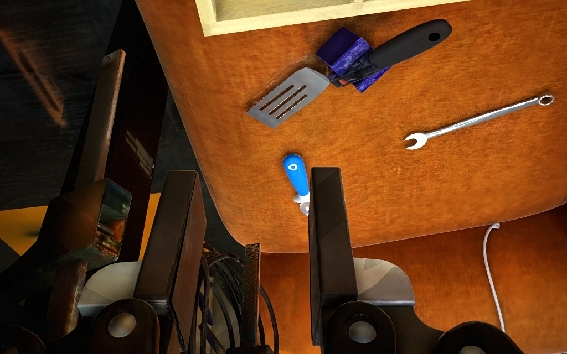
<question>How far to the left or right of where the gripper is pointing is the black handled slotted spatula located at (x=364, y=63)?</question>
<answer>Right 3.0 inches.</answer>
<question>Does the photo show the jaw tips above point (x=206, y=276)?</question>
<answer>Yes.</answer>
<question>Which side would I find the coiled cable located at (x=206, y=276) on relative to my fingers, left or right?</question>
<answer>Left.</answer>
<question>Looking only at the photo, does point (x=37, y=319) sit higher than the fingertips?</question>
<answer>No.</answer>
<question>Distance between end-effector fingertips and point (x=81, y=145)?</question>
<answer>Around 16.8 inches.</answer>
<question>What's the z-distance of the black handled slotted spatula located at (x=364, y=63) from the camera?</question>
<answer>Around 16.6 inches.</answer>
